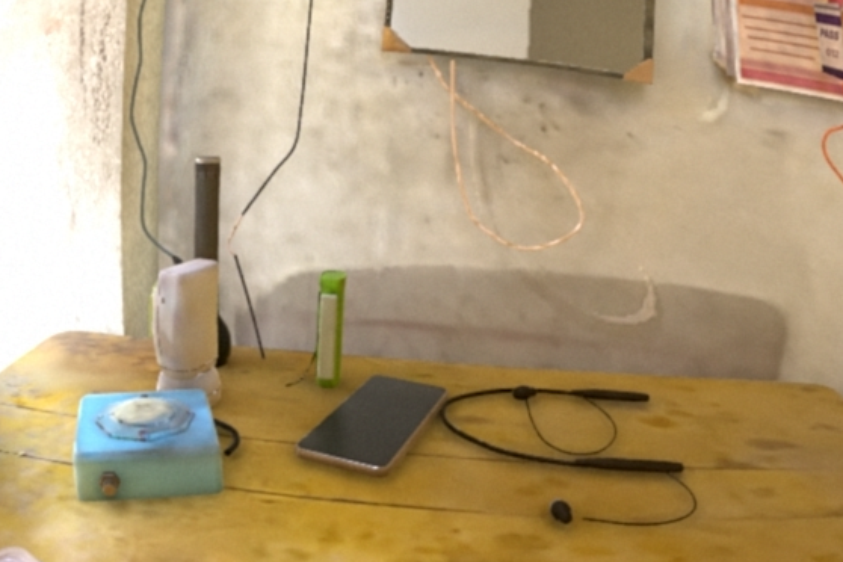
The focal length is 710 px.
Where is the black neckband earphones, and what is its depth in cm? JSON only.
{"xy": [639, 464], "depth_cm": 50.7}
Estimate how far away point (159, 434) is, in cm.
46.5
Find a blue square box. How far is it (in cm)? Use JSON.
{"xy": [182, 441], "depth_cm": 46.4}
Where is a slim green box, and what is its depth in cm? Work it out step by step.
Position in the image: (331, 366)
Edge pixels: (315, 374), (345, 277)
Span in pixels = sqrt((345 - 315)^2 + (374 - 277)^2) = 102 px
Physical span: about 9.8 cm
Depth = focal length * physical span / span in pixels = 710 * 9.8 / 102 = 68.2 cm
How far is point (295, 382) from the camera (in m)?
0.662
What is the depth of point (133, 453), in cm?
44.7
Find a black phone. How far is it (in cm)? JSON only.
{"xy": [378, 414], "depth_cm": 58.2}
